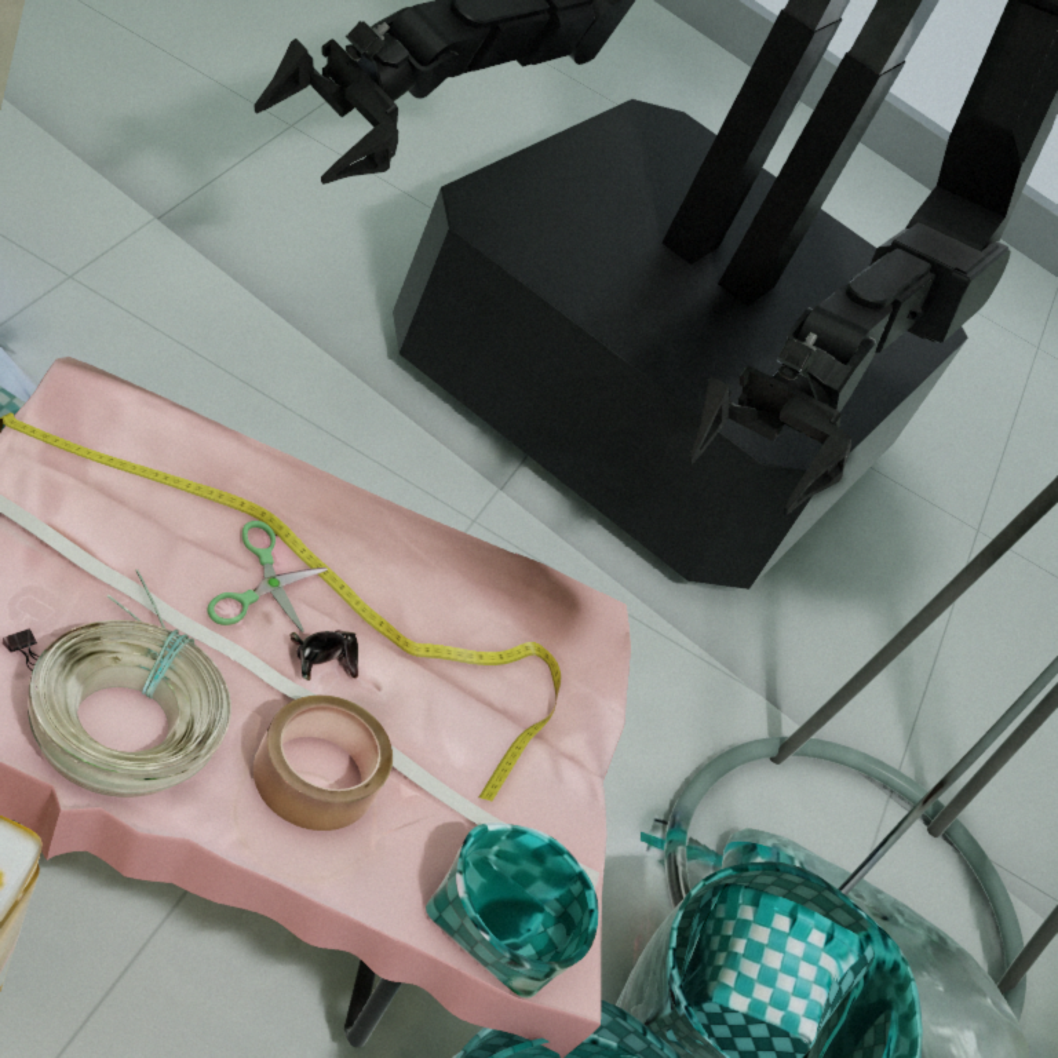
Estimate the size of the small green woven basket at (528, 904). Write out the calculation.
Real span: about 12.0 cm
Edges: (459, 848), (581, 958)
Apparent span = sqrt((581 - 459)^2 + (958 - 848)^2) = 164 px
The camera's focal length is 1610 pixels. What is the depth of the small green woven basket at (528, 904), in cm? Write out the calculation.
Depth = focal length * real span / apparent span = 1610 * 12.0 / 164 = 117.8 cm
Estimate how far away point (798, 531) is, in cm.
206.3
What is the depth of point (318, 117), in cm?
250.6
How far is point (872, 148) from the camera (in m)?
3.128
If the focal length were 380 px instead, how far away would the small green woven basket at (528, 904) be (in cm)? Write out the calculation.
Depth = focal length * real span / apparent span = 380 * 12.0 / 164 = 27.8 cm
